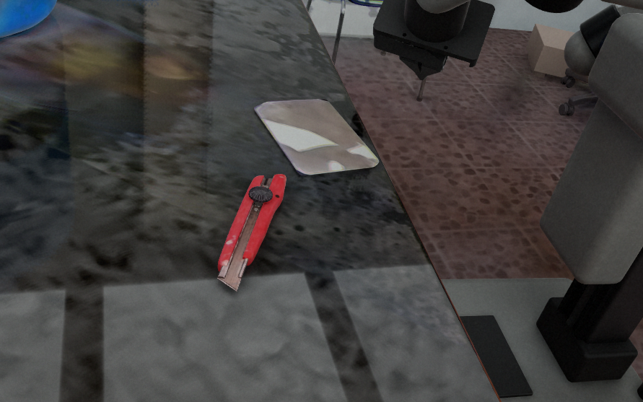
Query: What depth does the camera see the flat rectangular card at (296, 121) at?
Options: 731 mm | 352 mm
Result: 731 mm
Query: For this image, determine the depth of the red utility knife at (247, 229).
Options: 553 mm | 902 mm
Result: 553 mm
Query: Work out how far the spot at (154, 28) is from the camera's viewpoint.
Options: 870 mm | 1811 mm | 418 mm
Result: 870 mm
Query: Need depth of the spot at (292, 333) from the camera.
Options: 218 mm | 478 mm
Result: 478 mm
